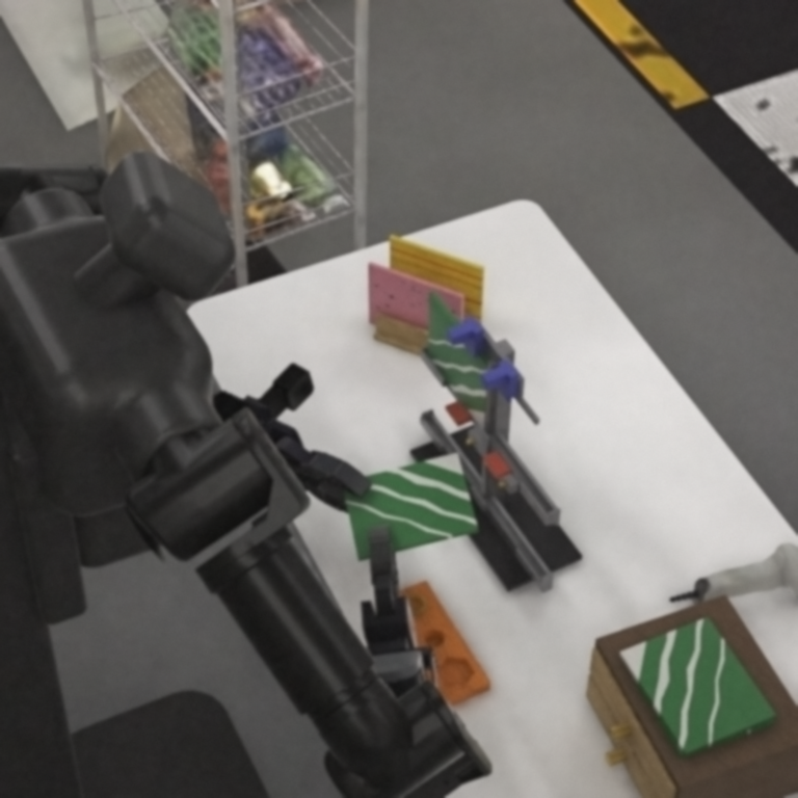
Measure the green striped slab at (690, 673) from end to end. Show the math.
Actual size ≈ 15.1 cm
Endpoints: (664, 633), (731, 736)
Apparent size = √((731 − 664)² + (736 − 633)²) = 123 px
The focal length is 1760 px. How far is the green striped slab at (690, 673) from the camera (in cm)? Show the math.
Distance from the camera = focal length × actual size / apparent size = 1760 × 15.1 / 123 = 216.1 cm
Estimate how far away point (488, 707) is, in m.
2.179
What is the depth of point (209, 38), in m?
3.156
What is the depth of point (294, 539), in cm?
330.0
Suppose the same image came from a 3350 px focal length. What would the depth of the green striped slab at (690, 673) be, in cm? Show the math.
Distance from the camera = focal length × actual size / apparent size = 3350 × 15.1 / 123 = 411.3 cm
